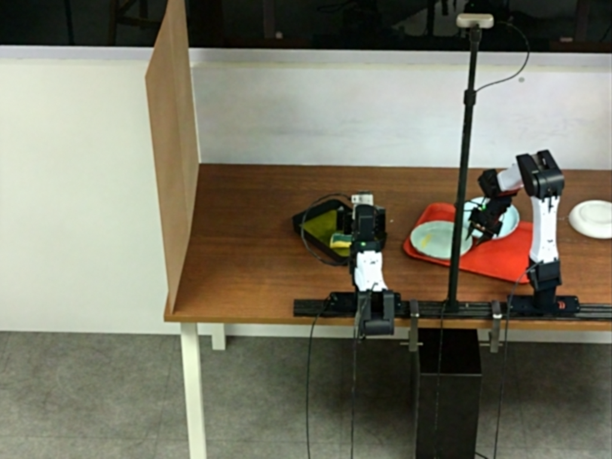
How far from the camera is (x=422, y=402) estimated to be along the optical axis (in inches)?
163.27

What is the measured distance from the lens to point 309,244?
160.93 inches

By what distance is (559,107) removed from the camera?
4294mm

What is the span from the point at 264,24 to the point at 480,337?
4.692ft

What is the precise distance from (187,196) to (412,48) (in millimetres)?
857

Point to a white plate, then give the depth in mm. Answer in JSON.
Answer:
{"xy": [590, 217], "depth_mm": 4151}

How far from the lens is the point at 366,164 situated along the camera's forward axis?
444.4 cm

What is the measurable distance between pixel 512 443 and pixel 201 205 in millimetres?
1289

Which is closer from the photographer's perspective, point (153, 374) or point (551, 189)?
point (551, 189)

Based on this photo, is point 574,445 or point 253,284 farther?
point 574,445

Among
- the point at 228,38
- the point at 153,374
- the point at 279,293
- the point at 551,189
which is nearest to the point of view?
the point at 551,189

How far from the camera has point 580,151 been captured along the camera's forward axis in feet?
14.386

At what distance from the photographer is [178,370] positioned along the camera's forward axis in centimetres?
473.6

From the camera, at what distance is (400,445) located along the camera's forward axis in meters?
4.425

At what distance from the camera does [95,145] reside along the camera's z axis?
14.583 feet

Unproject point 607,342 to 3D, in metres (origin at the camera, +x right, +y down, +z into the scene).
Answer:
(1.085, 0.406, 4.843)

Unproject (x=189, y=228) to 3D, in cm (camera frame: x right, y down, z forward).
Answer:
(-35.7, -0.5, 412.7)

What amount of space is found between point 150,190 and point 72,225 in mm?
322
